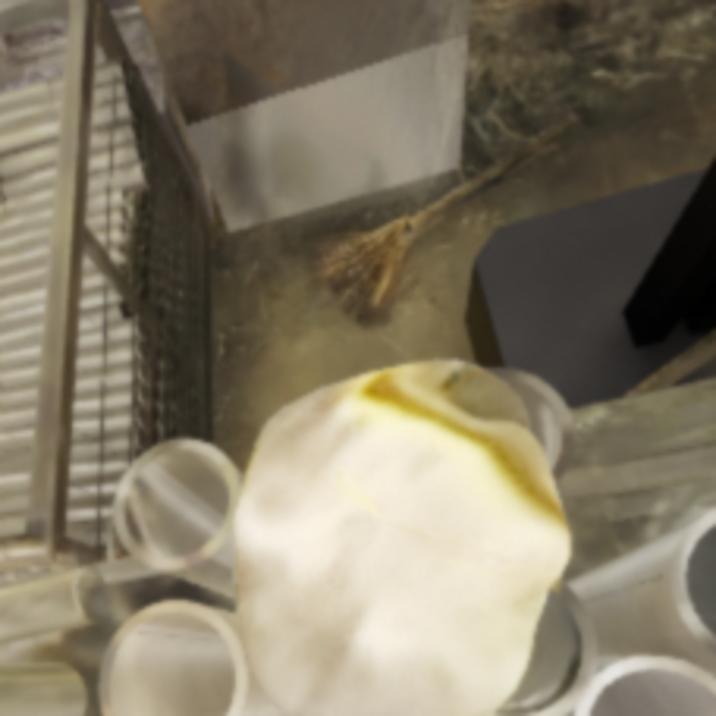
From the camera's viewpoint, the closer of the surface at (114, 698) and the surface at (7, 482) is the surface at (114, 698).
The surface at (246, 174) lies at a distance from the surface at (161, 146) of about 0.3 meters.
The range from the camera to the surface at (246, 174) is 1.6 meters.
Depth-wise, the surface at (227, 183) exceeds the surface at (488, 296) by 0.4 meters.
